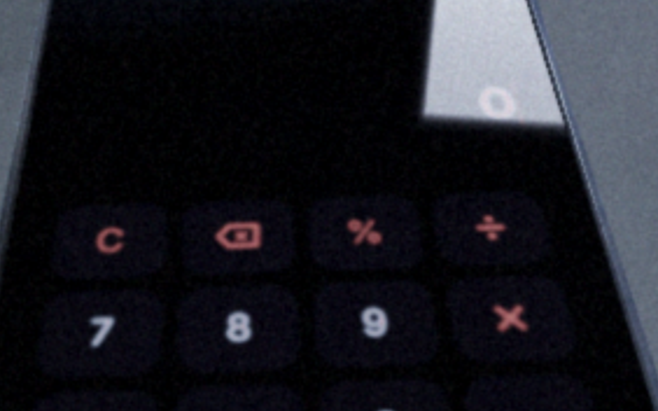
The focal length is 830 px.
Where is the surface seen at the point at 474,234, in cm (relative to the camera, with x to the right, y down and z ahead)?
(1.7, 0.4, 10.1)

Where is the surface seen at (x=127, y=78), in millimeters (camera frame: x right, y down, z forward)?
(-28, -17, 116)

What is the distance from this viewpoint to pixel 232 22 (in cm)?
12.4

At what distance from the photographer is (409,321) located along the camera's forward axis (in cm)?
9.3

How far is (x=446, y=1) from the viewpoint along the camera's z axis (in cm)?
12.9

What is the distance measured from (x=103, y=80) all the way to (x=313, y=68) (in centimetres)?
2.9

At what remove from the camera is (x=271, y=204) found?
0.337ft

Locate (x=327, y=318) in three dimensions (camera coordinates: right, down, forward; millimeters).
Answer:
(0, 13, 92)

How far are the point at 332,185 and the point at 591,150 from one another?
32.0 cm

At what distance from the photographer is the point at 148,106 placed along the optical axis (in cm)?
11.3

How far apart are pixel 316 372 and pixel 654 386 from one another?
0.117 feet

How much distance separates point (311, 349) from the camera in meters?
0.090

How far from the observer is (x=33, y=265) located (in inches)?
3.76

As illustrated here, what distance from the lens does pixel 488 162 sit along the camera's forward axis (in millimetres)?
108

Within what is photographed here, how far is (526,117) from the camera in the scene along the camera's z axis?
0.373 ft
